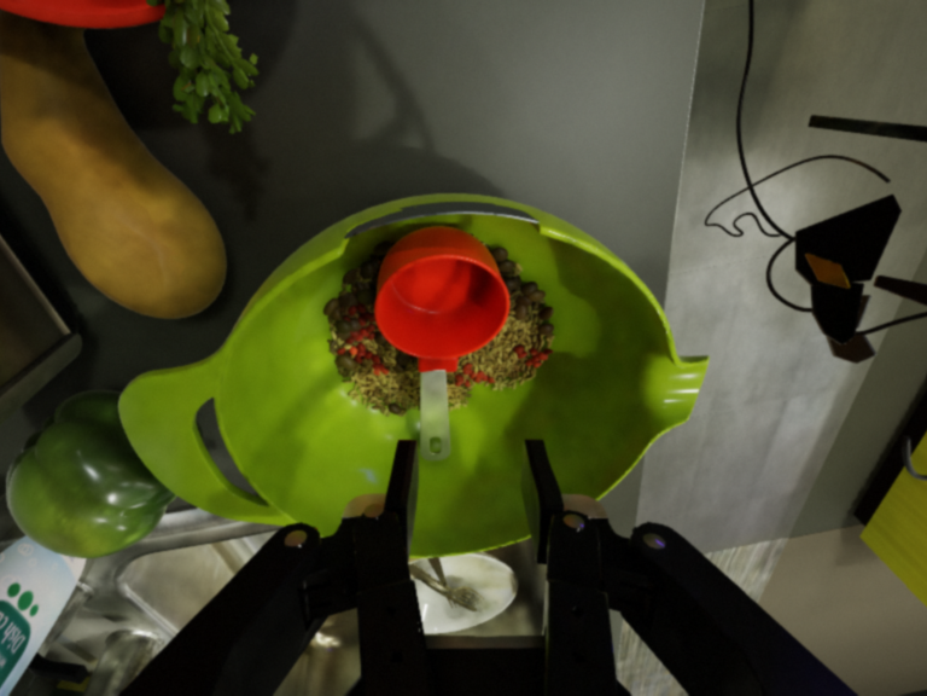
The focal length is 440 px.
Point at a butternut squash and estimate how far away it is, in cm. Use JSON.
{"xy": [122, 189], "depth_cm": 16.3}
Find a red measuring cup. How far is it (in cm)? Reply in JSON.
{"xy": [429, 301], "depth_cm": 23.2}
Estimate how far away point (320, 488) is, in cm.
23.2
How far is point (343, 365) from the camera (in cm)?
24.3
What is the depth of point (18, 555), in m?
0.262
